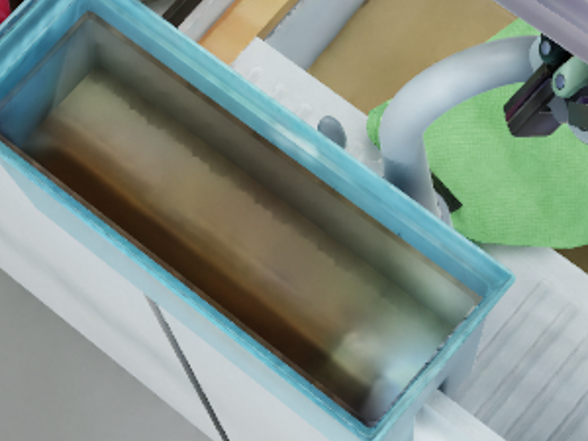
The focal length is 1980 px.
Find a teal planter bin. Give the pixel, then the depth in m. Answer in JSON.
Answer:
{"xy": [146, 183], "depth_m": 0.956}

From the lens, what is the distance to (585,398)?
1.003 meters

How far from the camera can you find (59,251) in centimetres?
134.7

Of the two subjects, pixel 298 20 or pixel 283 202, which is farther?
pixel 298 20

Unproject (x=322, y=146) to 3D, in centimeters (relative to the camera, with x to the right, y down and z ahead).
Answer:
(1.3, -3.3, 89.2)

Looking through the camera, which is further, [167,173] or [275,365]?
[167,173]

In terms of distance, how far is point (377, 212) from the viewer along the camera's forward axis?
89.2 cm

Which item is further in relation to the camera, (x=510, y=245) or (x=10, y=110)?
(x=510, y=245)

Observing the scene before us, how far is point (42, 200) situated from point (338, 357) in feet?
0.564

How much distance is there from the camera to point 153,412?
1626 millimetres

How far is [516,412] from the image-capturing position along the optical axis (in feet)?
3.292

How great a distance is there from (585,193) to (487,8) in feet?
0.628

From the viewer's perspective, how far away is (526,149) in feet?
3.419

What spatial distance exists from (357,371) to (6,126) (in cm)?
20.6

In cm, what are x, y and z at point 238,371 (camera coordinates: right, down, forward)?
(-3.4, 9.3, 122.1)

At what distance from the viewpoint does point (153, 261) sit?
2.902 ft

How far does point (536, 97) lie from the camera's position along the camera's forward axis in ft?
2.712

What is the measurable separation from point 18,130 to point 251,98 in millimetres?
126
